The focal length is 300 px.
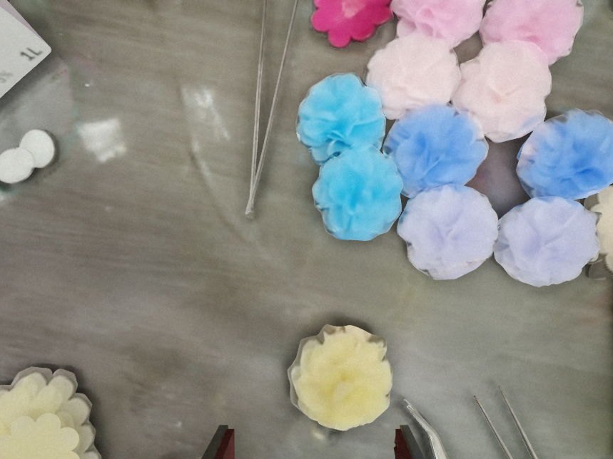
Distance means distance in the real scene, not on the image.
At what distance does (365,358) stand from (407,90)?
0.465 feet

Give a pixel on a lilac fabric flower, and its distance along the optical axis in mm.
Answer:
(567, 234), 142 mm

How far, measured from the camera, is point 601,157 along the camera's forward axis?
14.1 centimetres

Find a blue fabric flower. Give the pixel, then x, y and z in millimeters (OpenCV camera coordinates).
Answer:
(372, 196), at (35, -17, 151)

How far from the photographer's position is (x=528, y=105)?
0.147 metres

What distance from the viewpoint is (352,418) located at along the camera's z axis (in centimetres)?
14.7

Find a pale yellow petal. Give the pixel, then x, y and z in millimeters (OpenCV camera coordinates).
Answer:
(41, 435), at (-128, 99, 155)

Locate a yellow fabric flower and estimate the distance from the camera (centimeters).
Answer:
(327, 391), 14.7 centimeters

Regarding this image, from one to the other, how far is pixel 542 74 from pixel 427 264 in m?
0.114

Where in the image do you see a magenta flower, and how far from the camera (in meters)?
(350, 6), 0.166 meters

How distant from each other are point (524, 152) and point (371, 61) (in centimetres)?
9.8

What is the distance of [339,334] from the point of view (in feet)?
0.495

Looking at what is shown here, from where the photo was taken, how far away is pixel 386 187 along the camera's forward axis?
150 mm

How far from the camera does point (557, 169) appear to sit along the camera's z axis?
0.146m

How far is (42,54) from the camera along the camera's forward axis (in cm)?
16.8

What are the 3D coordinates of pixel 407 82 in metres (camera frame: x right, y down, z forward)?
(0.056, -0.081, 0.157)

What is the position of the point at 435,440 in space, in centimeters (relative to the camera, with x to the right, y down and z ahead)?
(6.5, 10.5, 15.0)

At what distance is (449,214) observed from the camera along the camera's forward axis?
14.7cm

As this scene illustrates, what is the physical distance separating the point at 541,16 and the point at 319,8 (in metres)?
0.121
